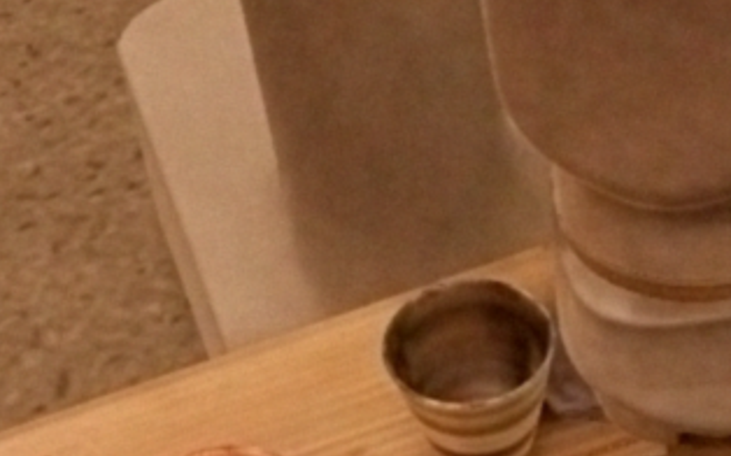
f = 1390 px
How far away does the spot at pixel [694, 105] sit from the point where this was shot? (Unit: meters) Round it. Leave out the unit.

0.31

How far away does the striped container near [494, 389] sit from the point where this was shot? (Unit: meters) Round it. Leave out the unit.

0.70

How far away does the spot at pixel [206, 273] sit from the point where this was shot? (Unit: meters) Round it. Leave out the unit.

1.07

